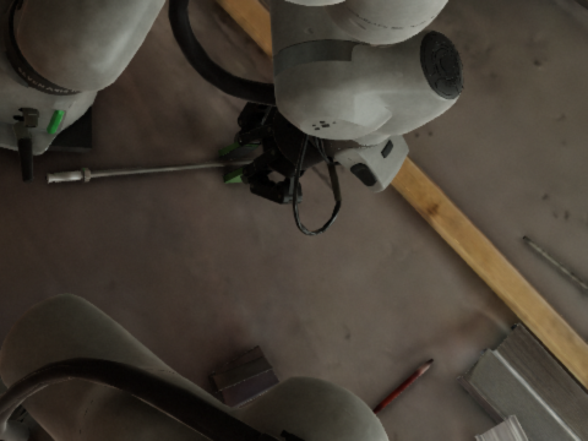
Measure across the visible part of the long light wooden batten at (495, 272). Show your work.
Actual span ≈ 3.6 cm
Edges: (485, 282), (508, 261)
Span in pixels = √((508 − 485)² + (282 − 261)²) = 31 px
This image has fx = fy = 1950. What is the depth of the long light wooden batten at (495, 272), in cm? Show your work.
Depth = focal length × actual span / span in pixels = 1950 × 3.6 / 31 = 226.5 cm
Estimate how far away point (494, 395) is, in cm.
216.3
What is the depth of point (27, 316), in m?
1.656
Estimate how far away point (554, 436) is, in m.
2.174
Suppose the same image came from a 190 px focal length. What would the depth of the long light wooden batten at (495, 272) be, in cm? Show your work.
Depth = focal length × actual span / span in pixels = 190 × 3.6 / 31 = 22.1 cm
